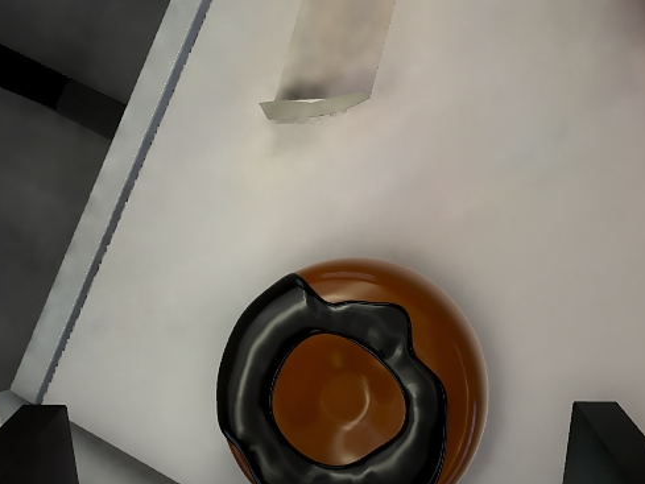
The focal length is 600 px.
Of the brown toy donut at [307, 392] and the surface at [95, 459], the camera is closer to the brown toy donut at [307, 392].
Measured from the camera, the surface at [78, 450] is 15.8 centimetres away.
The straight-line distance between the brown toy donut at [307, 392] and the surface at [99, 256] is 7.4 centimetres.
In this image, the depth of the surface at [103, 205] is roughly 16.2 centimetres.
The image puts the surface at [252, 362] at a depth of 12.5 centimetres.
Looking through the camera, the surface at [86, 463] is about 15.4 centimetres away.
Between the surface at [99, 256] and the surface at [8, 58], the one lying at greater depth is the surface at [8, 58].
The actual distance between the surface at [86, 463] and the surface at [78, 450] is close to 0.5 centimetres.
